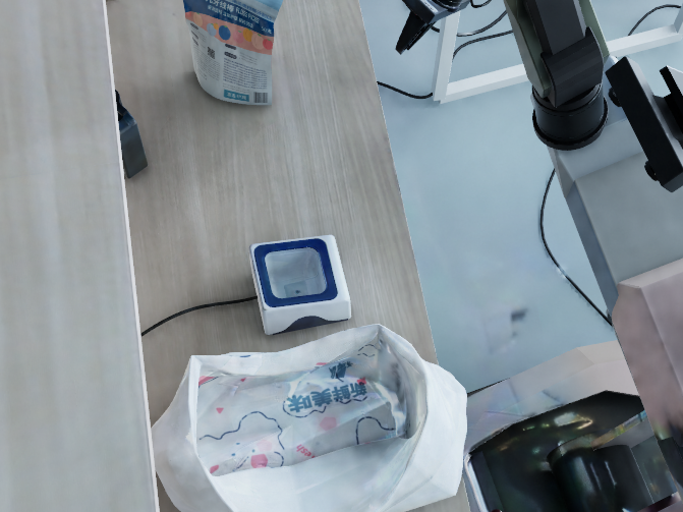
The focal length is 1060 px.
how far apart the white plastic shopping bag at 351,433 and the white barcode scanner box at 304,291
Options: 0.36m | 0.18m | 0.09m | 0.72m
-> 0.18m
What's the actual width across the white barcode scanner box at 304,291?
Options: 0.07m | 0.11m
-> 0.11m
